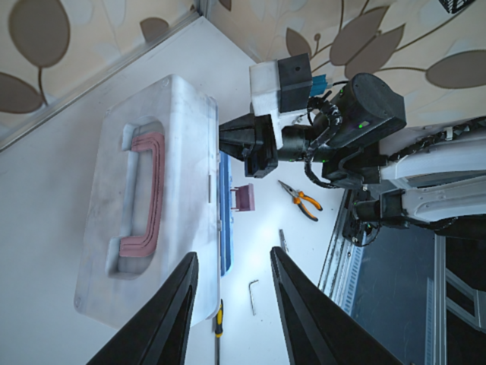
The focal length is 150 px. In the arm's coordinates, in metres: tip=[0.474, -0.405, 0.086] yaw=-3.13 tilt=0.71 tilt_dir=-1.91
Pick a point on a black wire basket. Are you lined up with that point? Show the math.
Black wire basket: at (468, 2)
Going straight down, the gripper lands at: (216, 240)
Offset right in the image ≈ 0.322 m
Offset up in the image ≈ 0.303 m
Image right, in the arm's axes = (cos(yaw), sin(yaw)) = (cos(-3.13), sin(-3.13)) = (-1.000, -0.012)
Image up, in the arm's axes = (-sin(yaw), cos(yaw)) = (0.012, -1.000)
Move = offset right * image right + offset up * image up = 0.322 * (-1.000, -0.012) + 0.303 * (0.012, -1.000) = (-0.318, -0.307) m
Goal = tip + move = (0.474, -0.405) + (-0.318, -0.307) = (0.156, -0.712) m
Length of the move = sqrt((-0.318)^2 + (-0.307)^2) = 0.442 m
Lined up (within 0.02 m)? 0.442 >= 0.02, so no
